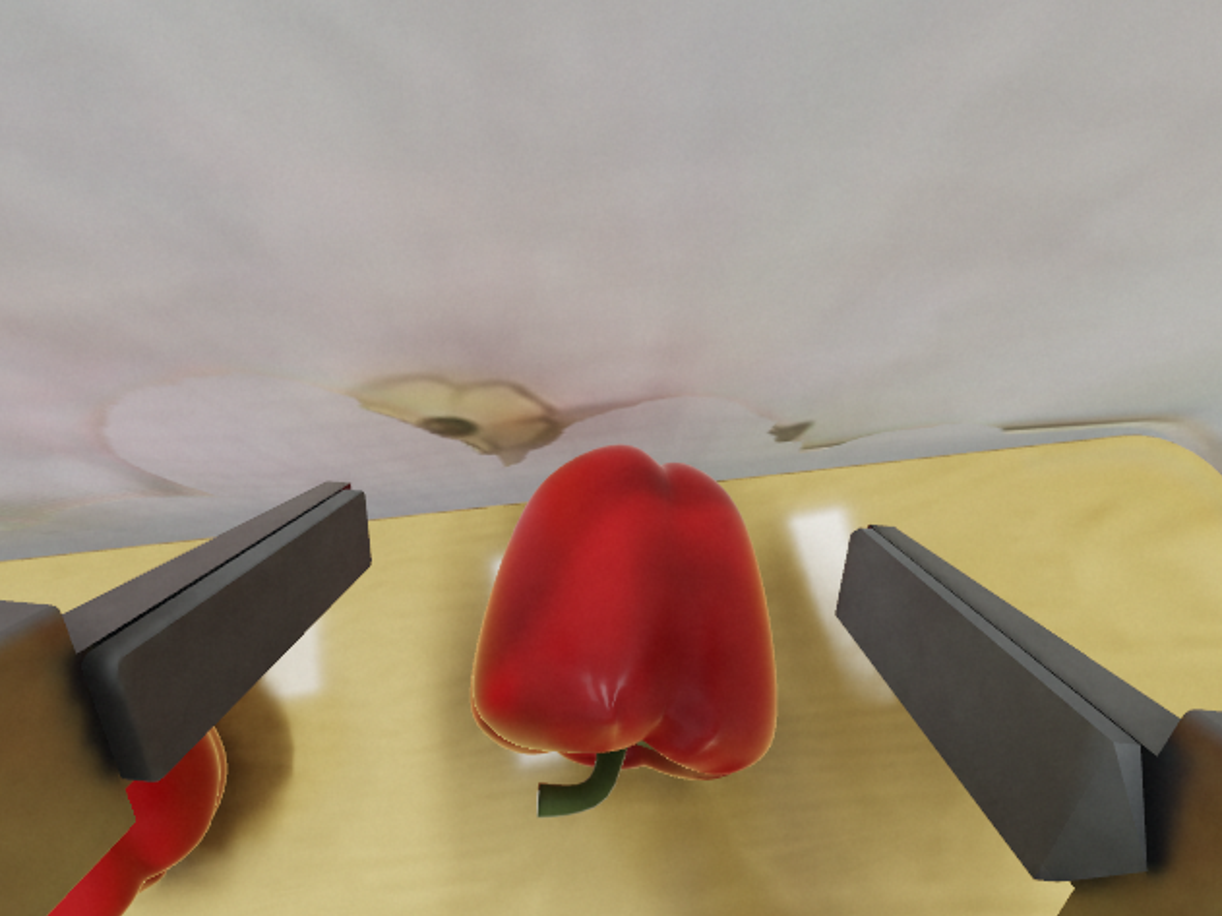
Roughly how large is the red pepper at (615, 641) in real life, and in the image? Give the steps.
True span ≈ 8.0 cm
Edges: (570, 461), (647, 766)
Apparent span = √((647 − 570)² + (766 − 461)²) = 315 px
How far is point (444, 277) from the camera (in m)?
0.075
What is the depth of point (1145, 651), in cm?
15.5
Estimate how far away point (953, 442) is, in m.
0.193
